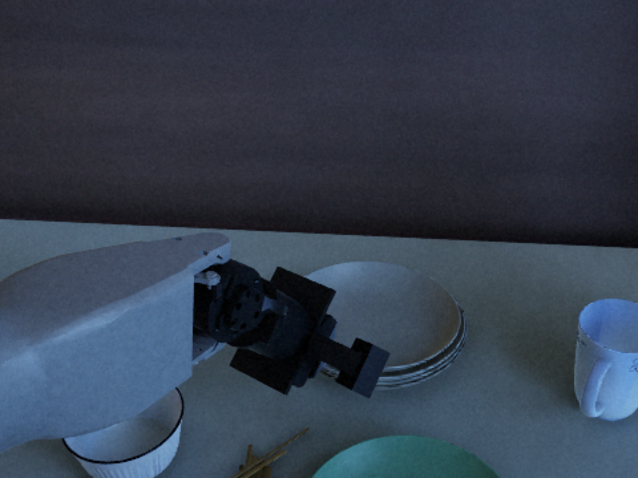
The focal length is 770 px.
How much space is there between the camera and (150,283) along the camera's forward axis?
19.99 inches

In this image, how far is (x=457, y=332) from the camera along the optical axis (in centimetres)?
80.5

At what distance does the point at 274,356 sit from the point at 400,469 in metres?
0.16

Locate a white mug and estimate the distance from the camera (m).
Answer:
(626,355), 0.695 m

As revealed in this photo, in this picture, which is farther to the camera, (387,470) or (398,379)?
(398,379)

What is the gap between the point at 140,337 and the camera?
499 millimetres

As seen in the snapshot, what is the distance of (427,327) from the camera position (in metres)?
0.85

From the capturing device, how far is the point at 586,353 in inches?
28.60

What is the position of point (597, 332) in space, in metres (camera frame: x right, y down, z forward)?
(0.283, 0.095, 0.777)

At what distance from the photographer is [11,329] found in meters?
0.46

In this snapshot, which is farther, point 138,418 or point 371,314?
point 371,314

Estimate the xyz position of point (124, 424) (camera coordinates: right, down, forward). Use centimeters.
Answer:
(-19.7, 18.7, 78.2)

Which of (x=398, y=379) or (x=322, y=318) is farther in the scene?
(x=398, y=379)

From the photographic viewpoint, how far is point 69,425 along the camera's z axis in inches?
19.05

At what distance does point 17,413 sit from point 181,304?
0.410ft

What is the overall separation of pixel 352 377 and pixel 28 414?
273 millimetres

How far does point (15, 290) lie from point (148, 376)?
0.10 meters

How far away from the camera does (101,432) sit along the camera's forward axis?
770 mm
